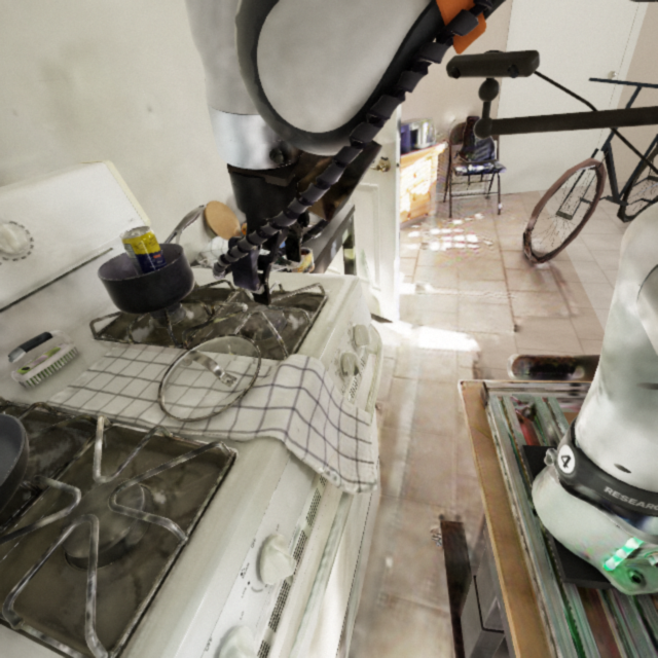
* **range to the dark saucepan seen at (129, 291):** 66.2 centimeters
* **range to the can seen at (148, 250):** 64.5 centimeters
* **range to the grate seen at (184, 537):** 37.4 centimeters
